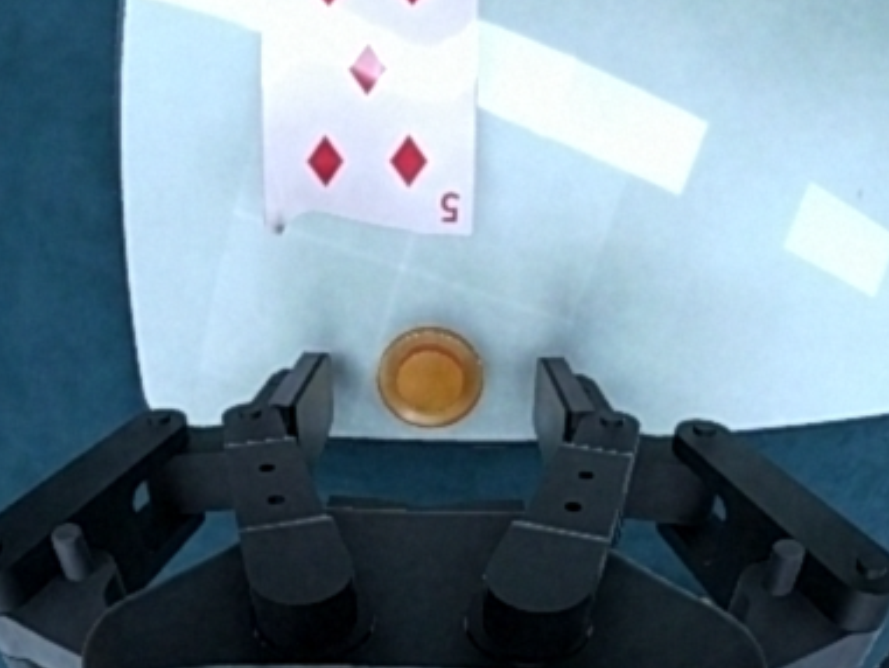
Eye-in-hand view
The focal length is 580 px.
> Tell me how far the end effector's fingertips are from the playing card at x=372, y=22. (Unit: mm) Digits only.
99
> In end-effector terms, how much left/right and up/down until the tool tip points at the white board at x=792, y=223, in mm? Digits only. Positive means right and up.
[108, 45]
> Per the end effector's camera, does it need to go up or down to point at the surface at x=78, y=447?
down
